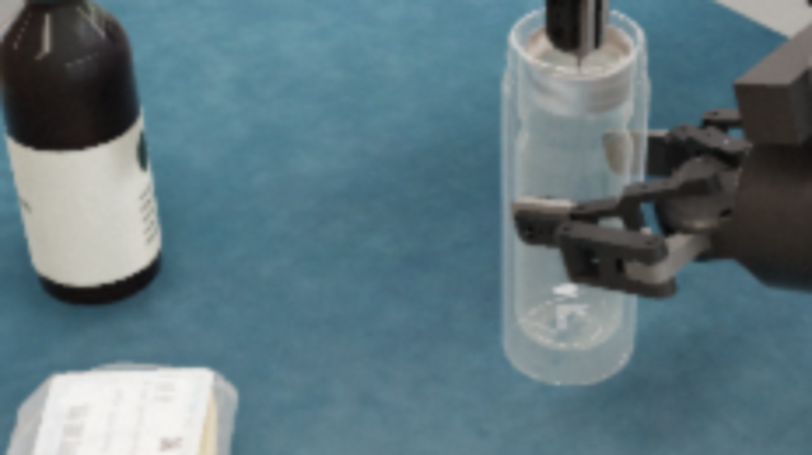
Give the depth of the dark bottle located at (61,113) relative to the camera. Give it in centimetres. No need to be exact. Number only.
76
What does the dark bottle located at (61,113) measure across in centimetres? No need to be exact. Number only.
6
